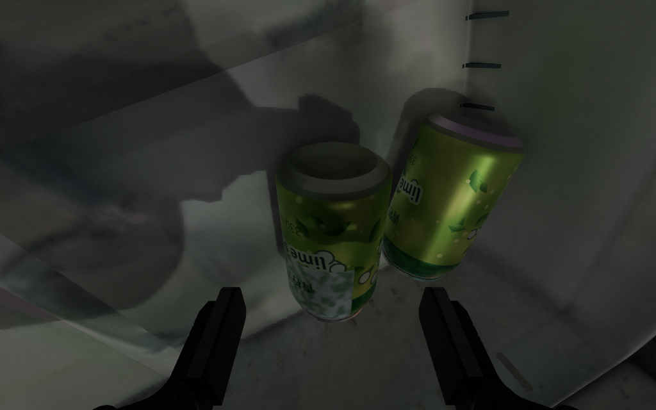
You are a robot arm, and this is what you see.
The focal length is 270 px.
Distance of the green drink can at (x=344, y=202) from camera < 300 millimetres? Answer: yes
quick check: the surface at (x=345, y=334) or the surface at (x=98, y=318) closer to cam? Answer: the surface at (x=98, y=318)
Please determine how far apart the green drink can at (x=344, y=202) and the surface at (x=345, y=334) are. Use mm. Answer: 173 millimetres
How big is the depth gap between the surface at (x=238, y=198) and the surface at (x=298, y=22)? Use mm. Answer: 44 millimetres
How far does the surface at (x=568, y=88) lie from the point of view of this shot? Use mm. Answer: 149 millimetres
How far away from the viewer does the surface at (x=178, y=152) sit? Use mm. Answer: 150 millimetres
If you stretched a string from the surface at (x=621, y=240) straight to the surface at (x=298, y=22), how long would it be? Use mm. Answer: 232 millimetres
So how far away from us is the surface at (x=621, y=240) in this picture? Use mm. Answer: 170 millimetres
